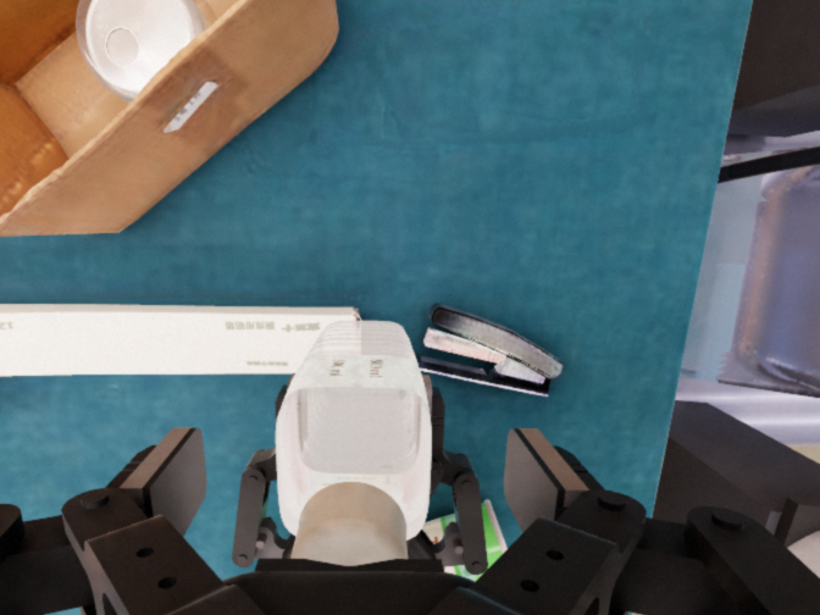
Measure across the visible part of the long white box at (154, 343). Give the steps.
Actual size ≈ 5.6 cm
Edge pixels: (154, 305), (154, 374)
Size in pixels = 374 − 305 = 69 px
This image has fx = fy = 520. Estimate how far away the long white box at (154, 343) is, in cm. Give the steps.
Depth = focal length × actual size / size in pixels = 520 × 5.6 / 69 = 42.2 cm
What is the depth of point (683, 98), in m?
0.373
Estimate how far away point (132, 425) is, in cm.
46.7
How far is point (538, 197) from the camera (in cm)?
39.6
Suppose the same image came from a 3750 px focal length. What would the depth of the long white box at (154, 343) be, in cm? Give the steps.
Depth = focal length × actual size / size in pixels = 3750 × 5.6 / 69 = 304.3 cm
